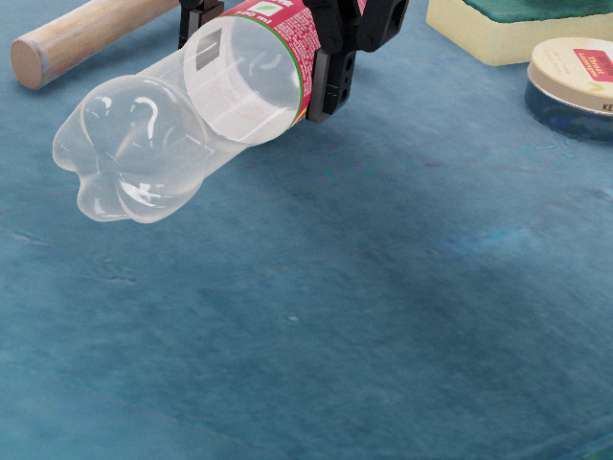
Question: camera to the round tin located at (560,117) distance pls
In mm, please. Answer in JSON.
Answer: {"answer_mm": 744}

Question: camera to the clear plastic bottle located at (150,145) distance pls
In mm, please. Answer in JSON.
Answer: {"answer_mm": 573}

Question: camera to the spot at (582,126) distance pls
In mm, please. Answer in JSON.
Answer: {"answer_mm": 740}

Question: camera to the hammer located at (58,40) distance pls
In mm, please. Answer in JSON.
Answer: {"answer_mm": 706}

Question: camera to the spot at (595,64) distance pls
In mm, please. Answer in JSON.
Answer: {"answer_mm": 760}

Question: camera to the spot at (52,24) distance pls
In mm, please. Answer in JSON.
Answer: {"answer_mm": 712}

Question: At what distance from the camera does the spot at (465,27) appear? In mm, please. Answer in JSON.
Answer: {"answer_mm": 824}

